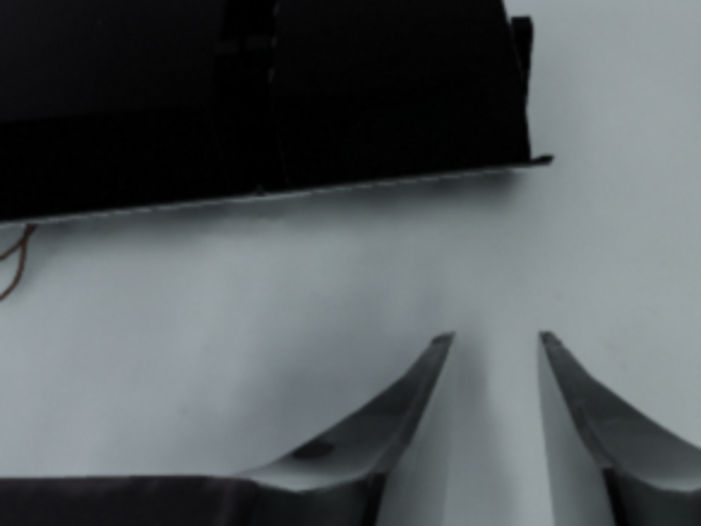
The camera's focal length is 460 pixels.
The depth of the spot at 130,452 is 23.5 cm.
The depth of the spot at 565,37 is 28.1 cm.
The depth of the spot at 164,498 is 3.8 cm.
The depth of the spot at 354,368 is 22.2 cm.
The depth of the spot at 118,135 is 21.4 cm.
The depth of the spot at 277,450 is 21.6 cm.
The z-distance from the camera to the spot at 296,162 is 20.2 cm.
